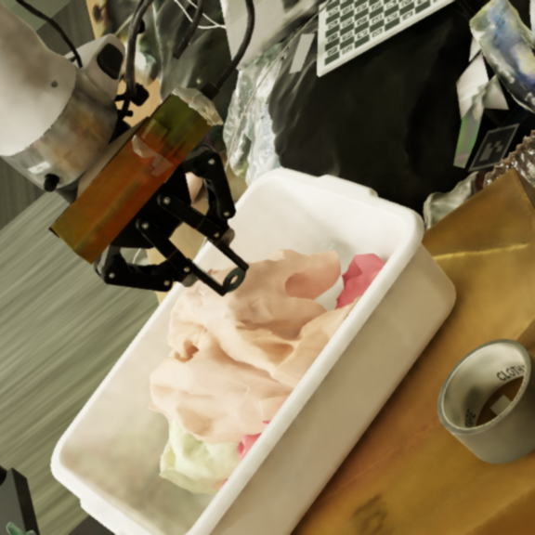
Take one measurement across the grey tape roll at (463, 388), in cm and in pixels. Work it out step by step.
Real span: about 9.4 cm
Edge pixels: (486, 342), (486, 461)
Span in pixels = 461 - 342 = 119 px
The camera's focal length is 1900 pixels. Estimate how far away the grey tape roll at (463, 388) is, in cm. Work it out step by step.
Distance from the camera = focal length * real span / span in pixels = 1900 * 9.4 / 119 = 150.1 cm
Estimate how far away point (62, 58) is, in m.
1.39
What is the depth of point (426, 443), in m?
1.55
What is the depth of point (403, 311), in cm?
158.9
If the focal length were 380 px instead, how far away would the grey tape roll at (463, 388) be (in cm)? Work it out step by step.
Distance from the camera = focal length * real span / span in pixels = 380 * 9.4 / 119 = 30.0 cm
